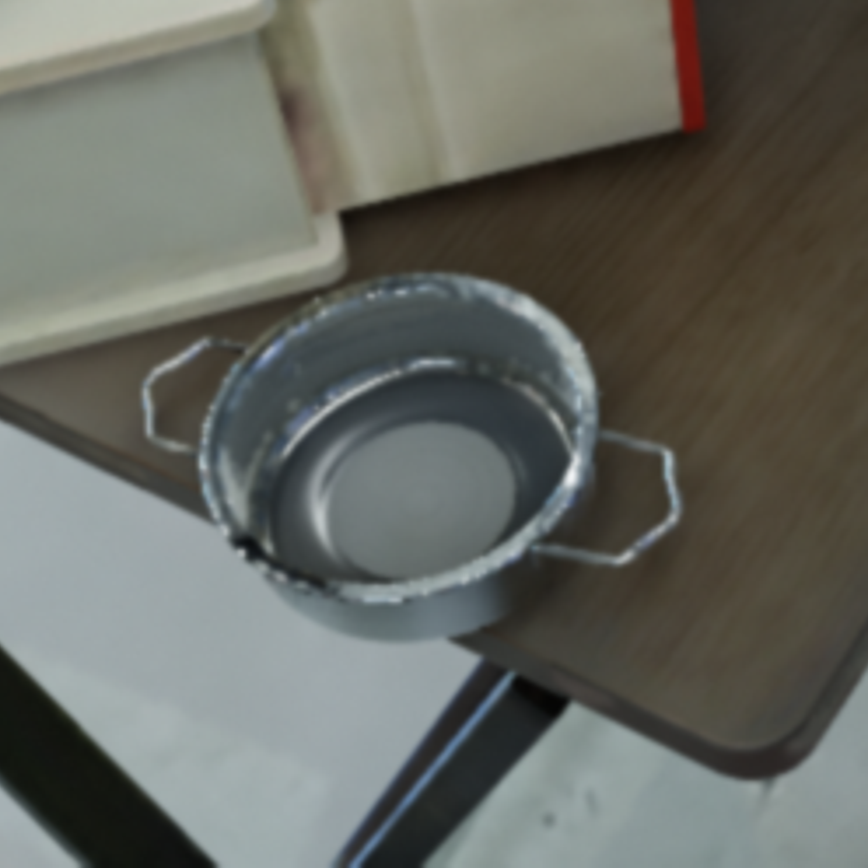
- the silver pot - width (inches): 4
